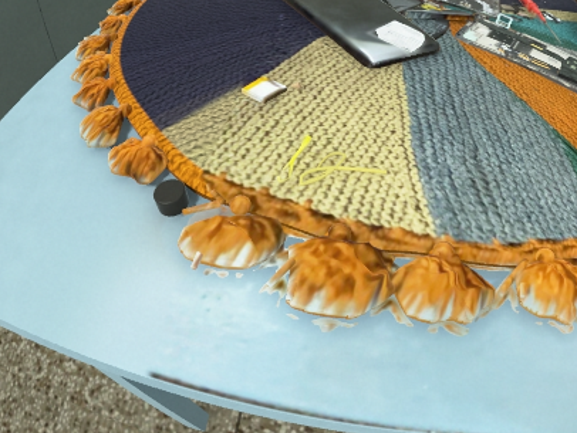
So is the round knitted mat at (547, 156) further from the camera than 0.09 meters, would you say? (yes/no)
yes
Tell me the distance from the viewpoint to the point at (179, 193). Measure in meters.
0.183
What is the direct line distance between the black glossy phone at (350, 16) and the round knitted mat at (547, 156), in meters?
0.186
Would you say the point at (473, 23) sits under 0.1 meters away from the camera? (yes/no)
no
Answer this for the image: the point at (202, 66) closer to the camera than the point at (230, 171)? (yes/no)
no
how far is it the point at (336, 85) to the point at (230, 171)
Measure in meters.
0.093
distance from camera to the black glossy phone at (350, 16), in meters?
0.290
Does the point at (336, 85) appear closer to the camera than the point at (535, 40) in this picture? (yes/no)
yes
